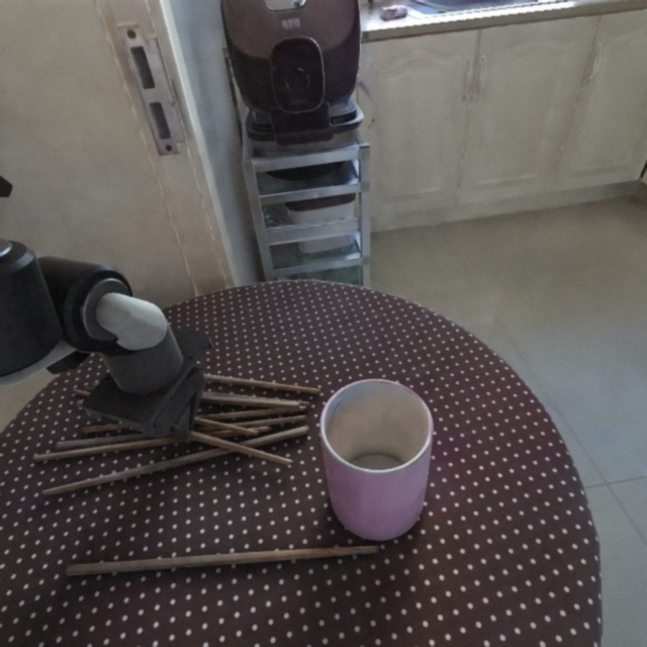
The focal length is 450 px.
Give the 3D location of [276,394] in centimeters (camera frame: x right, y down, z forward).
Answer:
(-5.2, 7.8, 49.1)

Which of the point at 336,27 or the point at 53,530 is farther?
the point at 336,27

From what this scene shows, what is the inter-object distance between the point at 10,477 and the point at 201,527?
8.35 inches

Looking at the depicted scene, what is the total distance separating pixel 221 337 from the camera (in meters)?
0.565

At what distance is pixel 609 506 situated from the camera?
107.9 centimetres

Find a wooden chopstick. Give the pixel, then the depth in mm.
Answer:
(273, 457), 421 mm

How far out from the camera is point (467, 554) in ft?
1.167

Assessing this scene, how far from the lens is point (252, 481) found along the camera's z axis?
41.7 centimetres

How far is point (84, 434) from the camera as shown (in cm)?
47.4

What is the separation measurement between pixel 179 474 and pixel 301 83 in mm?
827

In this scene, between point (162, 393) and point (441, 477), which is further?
point (441, 477)

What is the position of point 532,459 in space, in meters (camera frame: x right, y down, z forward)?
(0.192, 0.125, 0.410)

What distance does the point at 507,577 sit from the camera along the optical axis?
341 millimetres

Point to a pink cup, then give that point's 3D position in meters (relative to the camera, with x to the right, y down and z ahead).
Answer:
[365,474], at (0.028, 0.101, 0.299)

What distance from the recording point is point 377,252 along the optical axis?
1947mm

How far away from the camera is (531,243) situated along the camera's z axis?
191.2cm

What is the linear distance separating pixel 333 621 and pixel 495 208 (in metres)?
2.068

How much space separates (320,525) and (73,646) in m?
0.202

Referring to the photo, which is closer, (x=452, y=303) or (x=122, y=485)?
(x=122, y=485)
